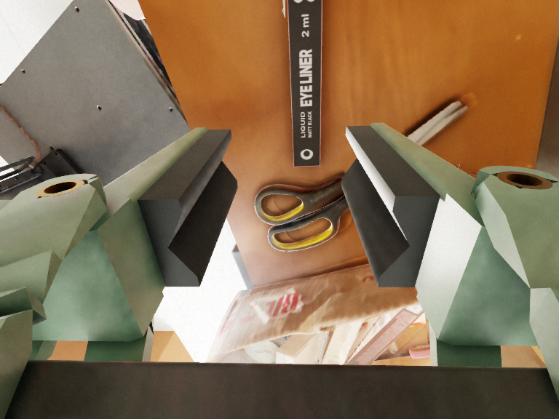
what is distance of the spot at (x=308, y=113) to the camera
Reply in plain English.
Approximately 8.3 in.
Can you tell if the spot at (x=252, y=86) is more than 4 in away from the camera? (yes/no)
yes
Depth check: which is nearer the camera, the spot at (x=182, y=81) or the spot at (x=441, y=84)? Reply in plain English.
The spot at (x=441, y=84) is in front.
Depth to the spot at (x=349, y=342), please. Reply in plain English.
Looks like 11.8 in.
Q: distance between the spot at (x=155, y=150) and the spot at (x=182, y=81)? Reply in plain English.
Straight line: 20.6 in.
